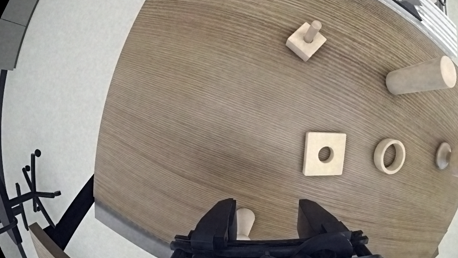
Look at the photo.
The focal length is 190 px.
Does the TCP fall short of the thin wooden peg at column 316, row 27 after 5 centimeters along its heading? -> no
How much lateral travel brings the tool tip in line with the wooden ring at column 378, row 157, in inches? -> right 5.2 inches
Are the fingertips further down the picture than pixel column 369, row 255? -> no
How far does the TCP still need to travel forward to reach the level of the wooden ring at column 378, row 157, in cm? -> 6.5 centimeters
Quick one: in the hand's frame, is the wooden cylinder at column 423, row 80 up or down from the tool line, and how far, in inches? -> up 4.1 inches
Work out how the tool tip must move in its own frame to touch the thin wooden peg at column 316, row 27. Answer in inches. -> right 1.7 inches, up 5.6 inches, forward 1.0 inches
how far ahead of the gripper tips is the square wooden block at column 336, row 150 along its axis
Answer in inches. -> 2.6 inches
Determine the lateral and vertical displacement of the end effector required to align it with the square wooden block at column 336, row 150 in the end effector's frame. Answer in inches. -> right 3.0 inches, up 1.2 inches
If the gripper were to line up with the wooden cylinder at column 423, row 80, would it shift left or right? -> right
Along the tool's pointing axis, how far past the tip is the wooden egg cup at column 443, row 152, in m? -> 0.065 meters
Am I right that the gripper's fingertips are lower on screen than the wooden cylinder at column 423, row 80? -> yes
